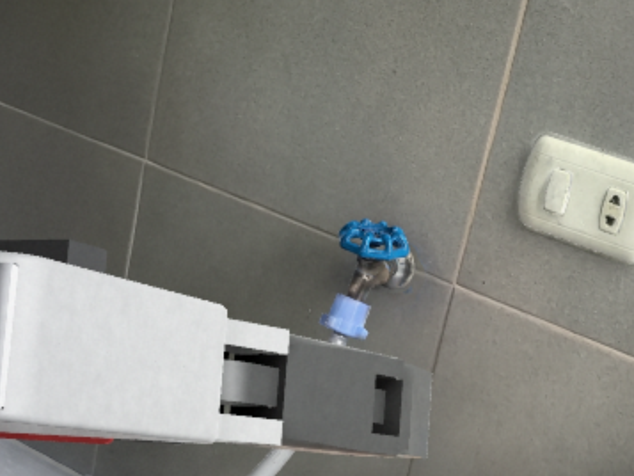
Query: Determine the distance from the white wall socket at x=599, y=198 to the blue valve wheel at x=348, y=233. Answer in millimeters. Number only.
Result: 205
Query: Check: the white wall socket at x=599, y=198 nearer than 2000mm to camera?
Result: Yes.
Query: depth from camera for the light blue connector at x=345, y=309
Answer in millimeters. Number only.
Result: 1190
